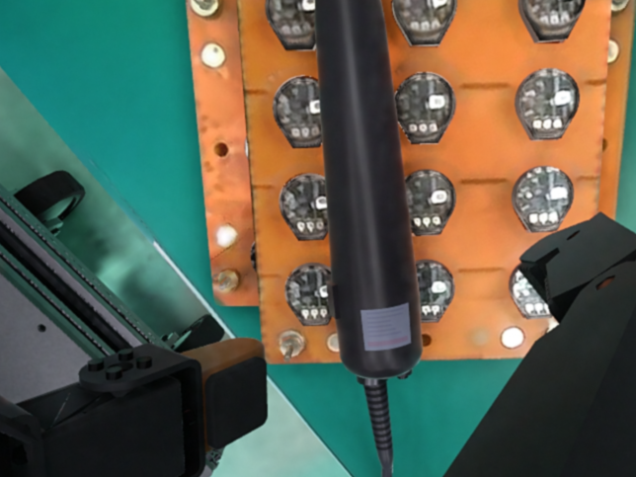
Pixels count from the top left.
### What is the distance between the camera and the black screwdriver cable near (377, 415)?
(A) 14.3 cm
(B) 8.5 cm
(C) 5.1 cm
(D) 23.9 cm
D

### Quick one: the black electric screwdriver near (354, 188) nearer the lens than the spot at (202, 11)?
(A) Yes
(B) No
A

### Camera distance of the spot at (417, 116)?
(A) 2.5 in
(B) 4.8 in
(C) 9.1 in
C

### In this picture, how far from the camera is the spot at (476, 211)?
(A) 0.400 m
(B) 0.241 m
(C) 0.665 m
B

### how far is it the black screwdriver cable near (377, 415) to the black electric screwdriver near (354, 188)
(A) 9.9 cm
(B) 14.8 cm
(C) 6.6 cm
A

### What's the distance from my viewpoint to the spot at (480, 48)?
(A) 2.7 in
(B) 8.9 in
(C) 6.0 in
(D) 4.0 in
B

